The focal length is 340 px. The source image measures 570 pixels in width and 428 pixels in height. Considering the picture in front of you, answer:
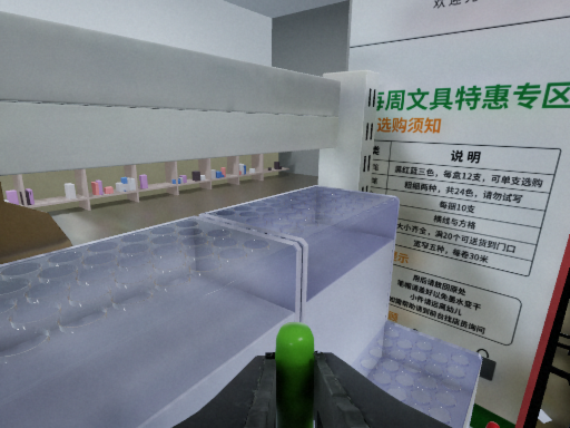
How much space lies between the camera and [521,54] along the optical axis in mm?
286

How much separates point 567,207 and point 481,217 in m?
0.07

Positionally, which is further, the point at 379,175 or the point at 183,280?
the point at 379,175

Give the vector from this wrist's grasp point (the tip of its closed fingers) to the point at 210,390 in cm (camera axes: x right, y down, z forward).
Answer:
(-3.2, 3.0, 5.1)

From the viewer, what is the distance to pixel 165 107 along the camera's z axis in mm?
193

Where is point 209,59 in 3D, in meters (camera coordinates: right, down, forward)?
(-0.047, -0.096, 0.210)

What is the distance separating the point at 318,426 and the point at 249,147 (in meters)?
0.20

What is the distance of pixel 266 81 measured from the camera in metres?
0.25

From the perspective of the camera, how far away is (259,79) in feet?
0.81

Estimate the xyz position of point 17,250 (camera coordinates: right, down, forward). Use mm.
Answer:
(-117, 16, 147)

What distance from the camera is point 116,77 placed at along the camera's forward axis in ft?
0.56

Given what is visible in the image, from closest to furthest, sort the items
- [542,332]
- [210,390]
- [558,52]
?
[210,390] → [558,52] → [542,332]

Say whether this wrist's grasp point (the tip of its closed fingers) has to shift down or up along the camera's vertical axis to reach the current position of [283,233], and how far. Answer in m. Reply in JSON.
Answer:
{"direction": "up", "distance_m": 0.030}

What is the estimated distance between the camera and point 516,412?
1.126ft

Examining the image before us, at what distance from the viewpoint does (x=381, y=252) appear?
276 mm

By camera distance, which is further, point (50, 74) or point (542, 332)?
point (542, 332)

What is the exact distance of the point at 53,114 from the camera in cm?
15.2

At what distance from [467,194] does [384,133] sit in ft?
0.35

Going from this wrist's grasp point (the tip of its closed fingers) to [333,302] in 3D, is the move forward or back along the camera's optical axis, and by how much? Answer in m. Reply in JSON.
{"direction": "forward", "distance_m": 0.133}

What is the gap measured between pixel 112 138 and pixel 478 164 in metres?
0.31

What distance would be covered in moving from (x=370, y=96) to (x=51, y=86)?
271 millimetres

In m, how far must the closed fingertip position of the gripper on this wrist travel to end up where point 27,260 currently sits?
0.13

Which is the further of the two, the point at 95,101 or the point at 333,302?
the point at 333,302

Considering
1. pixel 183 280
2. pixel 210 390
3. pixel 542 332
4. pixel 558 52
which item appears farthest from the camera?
pixel 542 332

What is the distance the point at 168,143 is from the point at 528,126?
0.30m

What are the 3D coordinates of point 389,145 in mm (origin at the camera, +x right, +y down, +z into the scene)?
(116, -76, 374)

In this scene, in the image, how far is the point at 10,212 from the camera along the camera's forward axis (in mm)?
142
